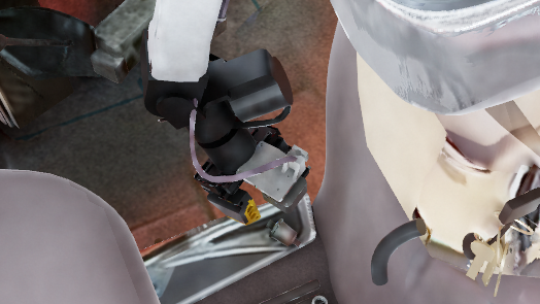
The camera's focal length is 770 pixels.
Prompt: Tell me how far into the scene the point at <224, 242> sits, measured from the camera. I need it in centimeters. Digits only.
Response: 102.9

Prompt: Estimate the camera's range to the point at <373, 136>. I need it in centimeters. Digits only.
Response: 72.4

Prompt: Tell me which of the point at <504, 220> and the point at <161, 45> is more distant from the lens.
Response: point at <161, 45>

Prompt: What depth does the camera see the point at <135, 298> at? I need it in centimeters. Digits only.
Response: 56.1

